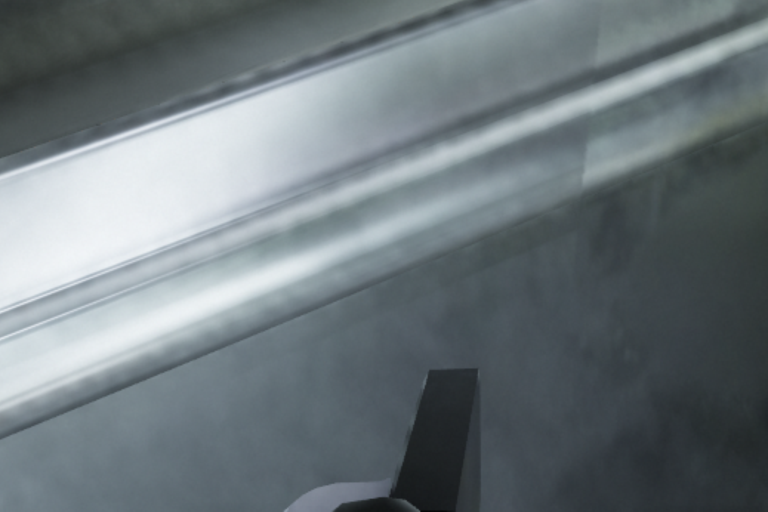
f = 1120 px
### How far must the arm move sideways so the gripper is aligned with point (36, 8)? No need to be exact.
left: 6 inches

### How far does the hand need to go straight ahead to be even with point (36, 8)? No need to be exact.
5 inches

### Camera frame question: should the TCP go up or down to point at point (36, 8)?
up

